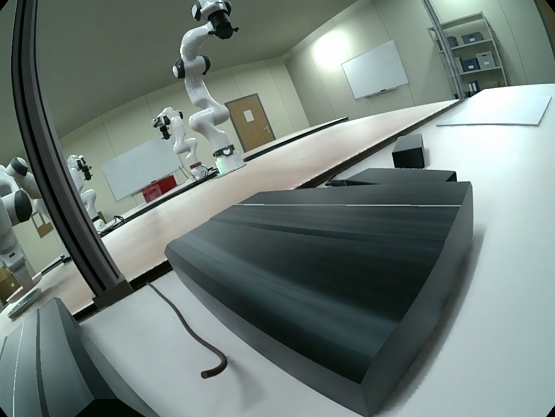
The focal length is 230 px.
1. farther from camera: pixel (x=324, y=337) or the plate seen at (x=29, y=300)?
The plate seen at (x=29, y=300)
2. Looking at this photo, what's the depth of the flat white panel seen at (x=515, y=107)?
35.7 cm
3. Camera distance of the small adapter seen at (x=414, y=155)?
27.0 cm
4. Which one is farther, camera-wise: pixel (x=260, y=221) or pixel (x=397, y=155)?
Pixel (x=397, y=155)
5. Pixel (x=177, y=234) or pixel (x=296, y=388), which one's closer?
Pixel (x=296, y=388)
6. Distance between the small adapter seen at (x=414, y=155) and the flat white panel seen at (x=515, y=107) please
51.7 cm
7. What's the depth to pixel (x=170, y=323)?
17.1 cm
